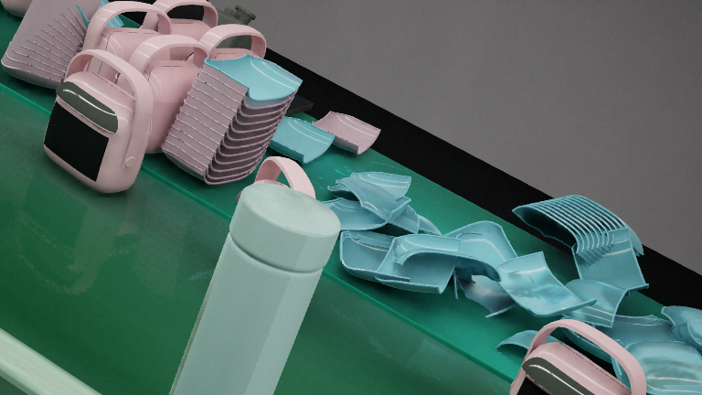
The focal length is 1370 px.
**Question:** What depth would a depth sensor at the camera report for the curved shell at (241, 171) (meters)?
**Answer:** 1.50 m.

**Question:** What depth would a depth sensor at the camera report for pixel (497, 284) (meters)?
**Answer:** 1.45 m.

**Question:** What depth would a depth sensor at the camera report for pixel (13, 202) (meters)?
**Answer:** 1.27 m.

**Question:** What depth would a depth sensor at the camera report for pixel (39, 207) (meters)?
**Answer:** 1.28 m.

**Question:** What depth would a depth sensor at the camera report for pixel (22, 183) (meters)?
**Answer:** 1.31 m.

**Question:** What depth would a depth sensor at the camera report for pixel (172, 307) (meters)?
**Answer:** 1.20 m.

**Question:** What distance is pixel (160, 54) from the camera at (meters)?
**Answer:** 1.53 m.

